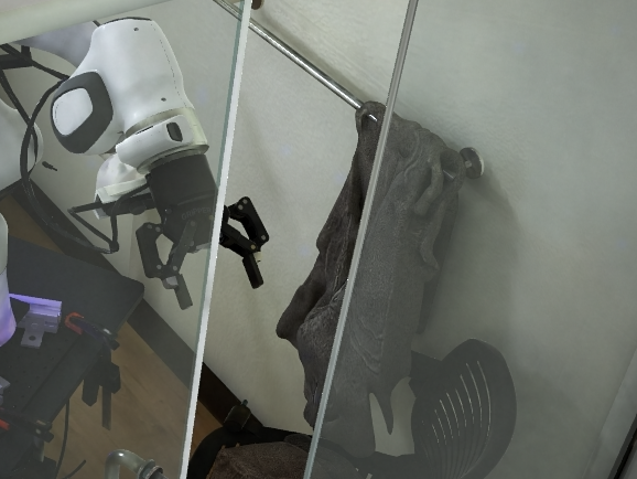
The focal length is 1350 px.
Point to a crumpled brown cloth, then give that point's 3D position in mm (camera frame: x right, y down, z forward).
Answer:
[279,462], at (-71, 403, 2428)

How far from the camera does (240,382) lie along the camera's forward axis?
3115 mm

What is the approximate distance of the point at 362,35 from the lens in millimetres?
2395

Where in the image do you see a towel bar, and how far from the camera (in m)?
[260, 32], 2.483 m

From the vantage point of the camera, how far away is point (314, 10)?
2476 millimetres

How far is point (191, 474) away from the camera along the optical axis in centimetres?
247.7

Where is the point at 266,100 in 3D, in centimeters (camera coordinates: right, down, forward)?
(-10.4, -27.5, 268.5)

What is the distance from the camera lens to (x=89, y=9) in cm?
89.5

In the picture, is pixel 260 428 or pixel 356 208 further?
pixel 260 428

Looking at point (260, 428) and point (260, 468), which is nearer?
point (260, 468)

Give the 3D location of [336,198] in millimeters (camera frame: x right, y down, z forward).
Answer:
(35, -80, 2603)

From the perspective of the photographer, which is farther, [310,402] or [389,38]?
[310,402]

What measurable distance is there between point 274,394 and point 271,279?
295 millimetres

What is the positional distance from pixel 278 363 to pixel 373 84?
0.798 meters

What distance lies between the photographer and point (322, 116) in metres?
2.557

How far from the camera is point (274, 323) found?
2.920 m

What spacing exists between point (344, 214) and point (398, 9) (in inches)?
15.88

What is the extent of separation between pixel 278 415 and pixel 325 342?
0.643 meters

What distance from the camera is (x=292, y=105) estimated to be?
2620 mm
